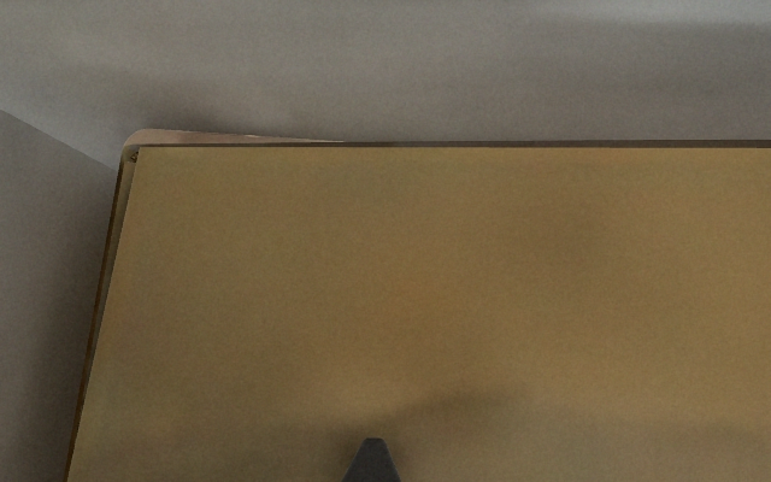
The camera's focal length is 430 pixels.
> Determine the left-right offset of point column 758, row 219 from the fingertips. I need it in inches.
Around 4.1 inches to the right.
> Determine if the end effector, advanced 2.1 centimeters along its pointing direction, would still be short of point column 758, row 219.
yes
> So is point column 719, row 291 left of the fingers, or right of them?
Should be right.
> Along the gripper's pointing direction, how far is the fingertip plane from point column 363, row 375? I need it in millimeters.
Close to 14 millimeters.
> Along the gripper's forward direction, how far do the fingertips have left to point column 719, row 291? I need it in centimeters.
Close to 2.5 centimeters.
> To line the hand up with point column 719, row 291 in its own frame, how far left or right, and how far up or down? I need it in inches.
Move 3.5 inches to the right and 1.2 inches up.
